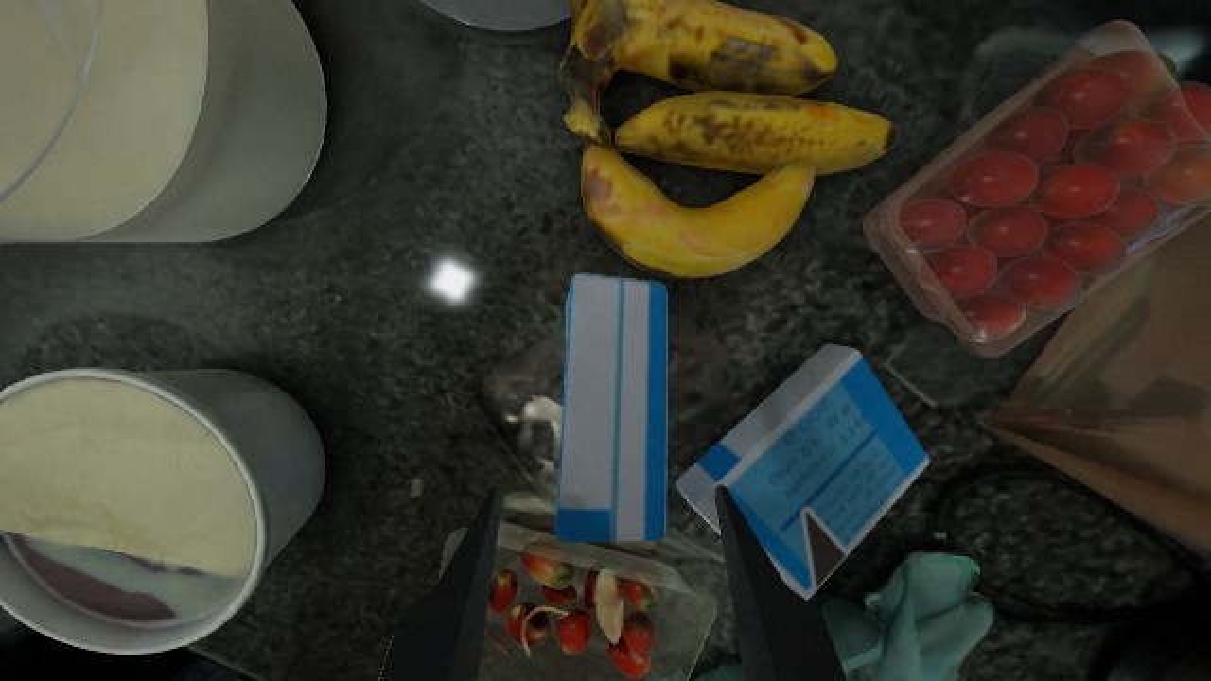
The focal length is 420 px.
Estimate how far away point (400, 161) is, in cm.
22.9
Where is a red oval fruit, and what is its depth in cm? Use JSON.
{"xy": [638, 625], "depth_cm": 24.4}
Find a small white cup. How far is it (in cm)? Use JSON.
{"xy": [193, 471], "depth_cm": 18.5}
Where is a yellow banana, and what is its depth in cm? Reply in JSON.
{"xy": [799, 135], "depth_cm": 19.3}
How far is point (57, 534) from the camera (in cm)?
18.9
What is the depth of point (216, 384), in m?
0.21
